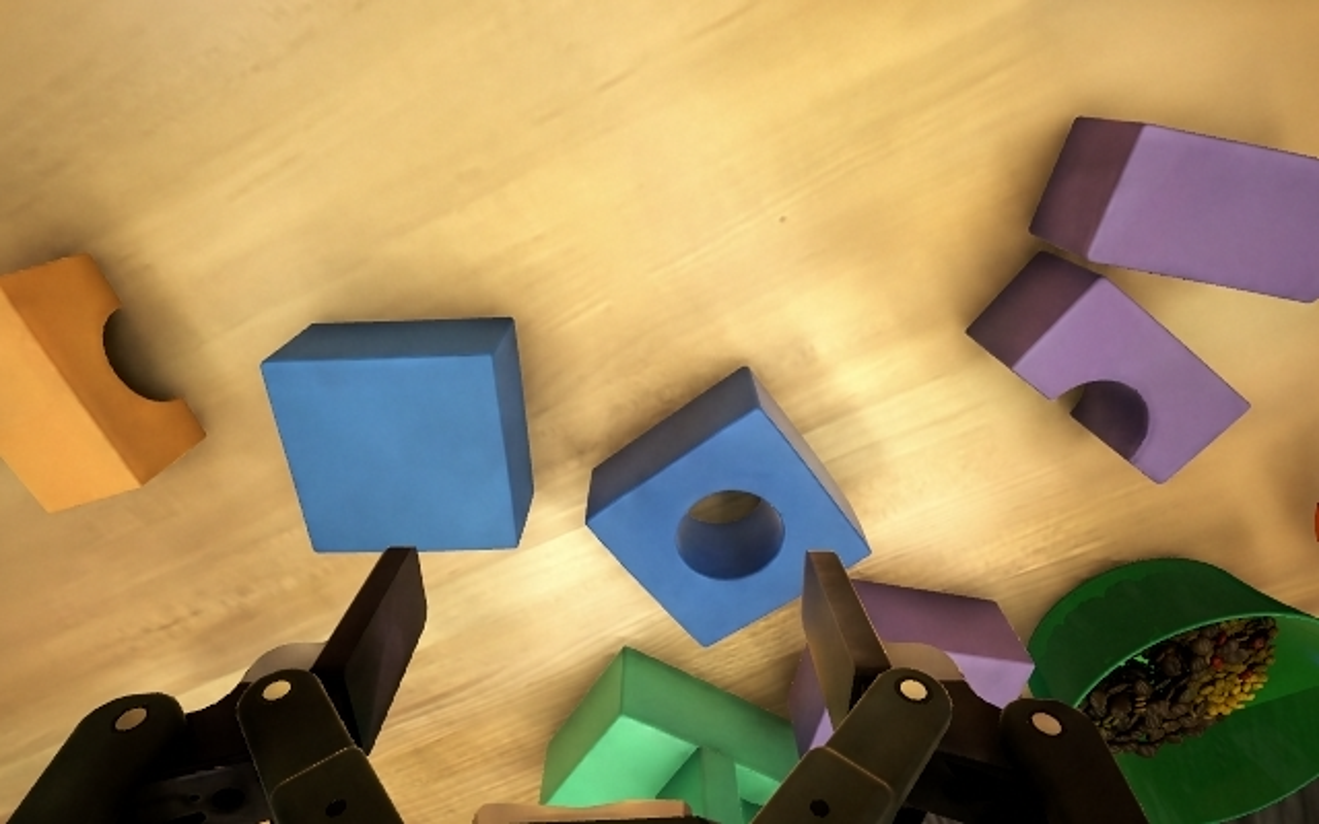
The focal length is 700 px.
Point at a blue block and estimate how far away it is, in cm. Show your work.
Location: (726, 581)
Edges: (657, 424), (781, 605)
Apparent size = √((781 - 657)² + (605 - 424)²) = 219 px
Actual size ≈ 8.2 cm
Depth = focal length × actual size / apparent size = 700 × 8.2 / 219 = 26.2 cm
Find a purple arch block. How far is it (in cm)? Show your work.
Location: (1052, 326)
Edges: (1010, 284), (1207, 445)
Apparent size = √((1207 - 1010)² + (445 - 284)²) = 254 px
Actual size ≈ 8.3 cm
Depth = focal length × actual size / apparent size = 700 × 8.3 / 254 = 22.9 cm
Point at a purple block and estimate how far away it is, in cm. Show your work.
Location: (1118, 190)
Edges: (1171, 275), (1199, 134)
Apparent size = √((1199 - 1171)² + (275 - 134)²) = 144 px
Actual size ≈ 3.9 cm
Depth = focal length × actual size / apparent size = 700 × 3.9 / 144 = 19.0 cm
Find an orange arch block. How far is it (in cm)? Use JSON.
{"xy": [58, 349], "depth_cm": 22.1}
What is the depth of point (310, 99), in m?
0.222
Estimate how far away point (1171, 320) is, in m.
0.256
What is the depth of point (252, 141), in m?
0.228
